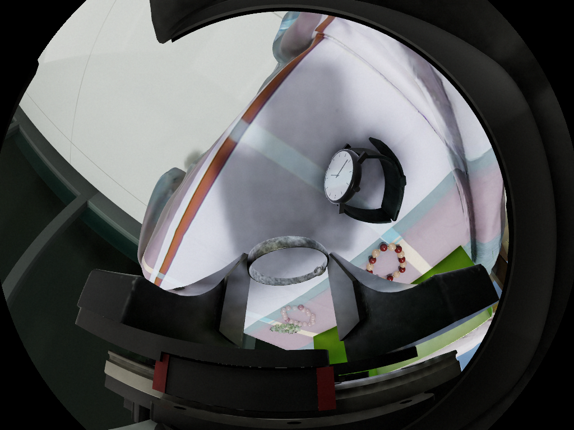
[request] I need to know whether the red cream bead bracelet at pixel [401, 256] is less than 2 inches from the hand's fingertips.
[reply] no
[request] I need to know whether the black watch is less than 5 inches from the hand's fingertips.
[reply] yes
